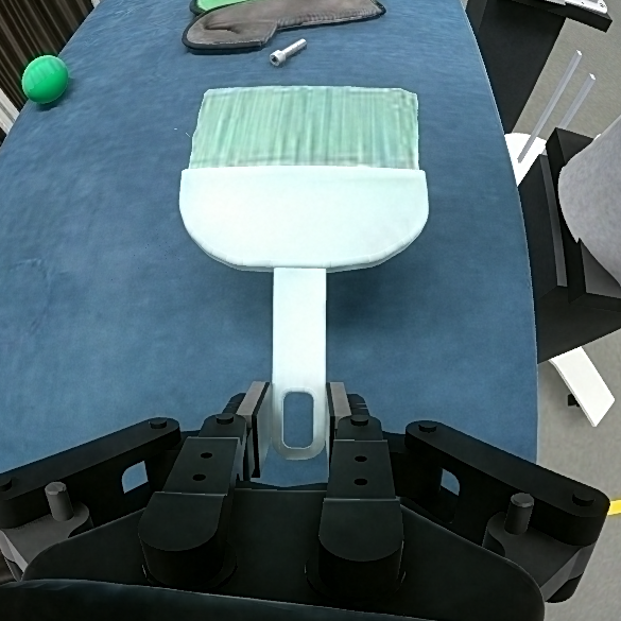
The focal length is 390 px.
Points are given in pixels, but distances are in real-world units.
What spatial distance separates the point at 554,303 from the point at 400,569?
13.38 inches

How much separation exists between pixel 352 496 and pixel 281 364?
9.3 centimetres

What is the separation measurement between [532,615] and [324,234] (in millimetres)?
151

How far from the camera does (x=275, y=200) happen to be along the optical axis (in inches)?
6.71

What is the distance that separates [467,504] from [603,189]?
0.880 ft

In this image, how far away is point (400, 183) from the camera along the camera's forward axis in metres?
0.173

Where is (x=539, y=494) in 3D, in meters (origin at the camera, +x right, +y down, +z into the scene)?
(0.045, 0.037, 0.063)

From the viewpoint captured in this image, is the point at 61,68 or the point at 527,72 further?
the point at 527,72

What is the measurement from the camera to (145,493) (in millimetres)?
98

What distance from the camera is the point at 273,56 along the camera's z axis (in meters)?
0.353

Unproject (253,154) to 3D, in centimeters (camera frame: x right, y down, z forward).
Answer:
(-2.8, -7.6, 18.0)

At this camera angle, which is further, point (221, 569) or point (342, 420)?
point (342, 420)

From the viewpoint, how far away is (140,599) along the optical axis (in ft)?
0.059

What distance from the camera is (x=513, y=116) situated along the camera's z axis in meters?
0.665

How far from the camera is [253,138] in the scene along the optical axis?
0.183m

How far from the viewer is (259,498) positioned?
7.1 cm

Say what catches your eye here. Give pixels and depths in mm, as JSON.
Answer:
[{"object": "hand brush", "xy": [275, 177], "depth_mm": 174}, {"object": "green ball", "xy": [40, 82], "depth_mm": 335}]

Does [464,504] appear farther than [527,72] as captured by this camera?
No
